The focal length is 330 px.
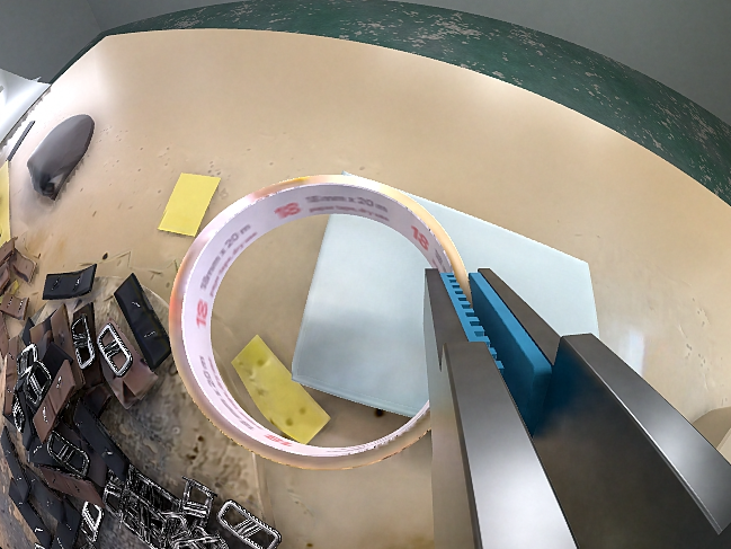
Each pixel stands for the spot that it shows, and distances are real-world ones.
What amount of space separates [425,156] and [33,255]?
387 millimetres

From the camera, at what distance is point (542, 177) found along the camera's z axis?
0.761 feet

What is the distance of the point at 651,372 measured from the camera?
0.548ft

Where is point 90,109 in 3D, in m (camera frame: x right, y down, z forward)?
(-0.372, -0.209, 0.301)

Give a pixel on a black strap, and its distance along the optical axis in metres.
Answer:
(157, 343), 0.164 metres

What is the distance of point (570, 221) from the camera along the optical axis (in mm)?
216

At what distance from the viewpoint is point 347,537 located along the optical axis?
143 millimetres

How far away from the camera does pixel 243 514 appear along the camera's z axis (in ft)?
0.434

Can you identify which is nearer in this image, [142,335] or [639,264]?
[142,335]

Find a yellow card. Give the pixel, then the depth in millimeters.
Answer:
[188,213], 223 millimeters

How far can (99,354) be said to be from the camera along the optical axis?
16.3cm

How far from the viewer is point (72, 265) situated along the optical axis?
211 millimetres

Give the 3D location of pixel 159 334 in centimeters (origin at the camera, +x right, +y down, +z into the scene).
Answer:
(-12.0, 3.5, 16.7)

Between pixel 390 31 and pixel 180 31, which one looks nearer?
pixel 180 31

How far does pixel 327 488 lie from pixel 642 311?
24.2 centimetres

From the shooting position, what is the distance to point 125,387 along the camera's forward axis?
0.155 m

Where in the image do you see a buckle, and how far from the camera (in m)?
(246, 529), 0.129 m

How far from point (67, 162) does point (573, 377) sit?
0.423m

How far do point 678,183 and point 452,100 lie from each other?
0.265 m

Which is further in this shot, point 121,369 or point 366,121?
point 366,121
